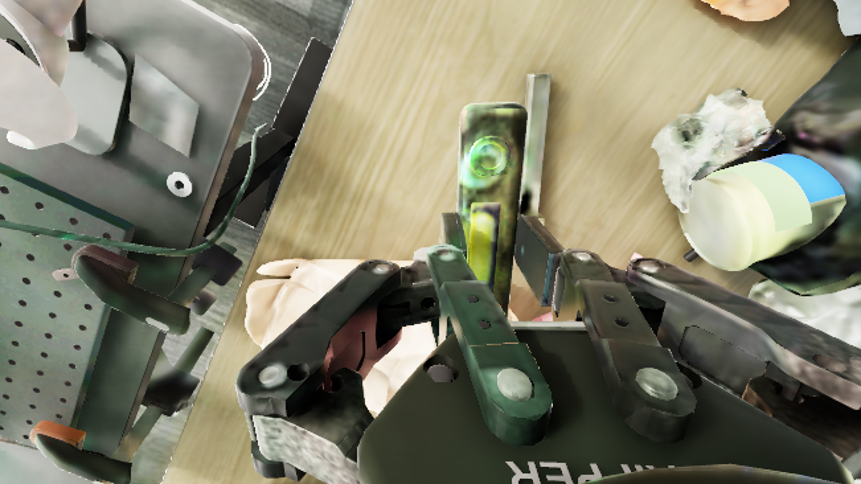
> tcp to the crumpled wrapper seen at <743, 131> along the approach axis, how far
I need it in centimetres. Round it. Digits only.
12
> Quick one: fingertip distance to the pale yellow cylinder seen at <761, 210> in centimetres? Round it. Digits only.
21
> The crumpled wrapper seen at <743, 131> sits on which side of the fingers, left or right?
right
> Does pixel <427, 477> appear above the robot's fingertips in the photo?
no
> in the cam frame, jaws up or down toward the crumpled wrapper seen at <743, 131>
up
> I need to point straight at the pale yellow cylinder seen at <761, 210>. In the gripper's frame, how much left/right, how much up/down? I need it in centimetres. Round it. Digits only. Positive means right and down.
19, 2
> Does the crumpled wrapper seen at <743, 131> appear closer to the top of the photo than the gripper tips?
yes
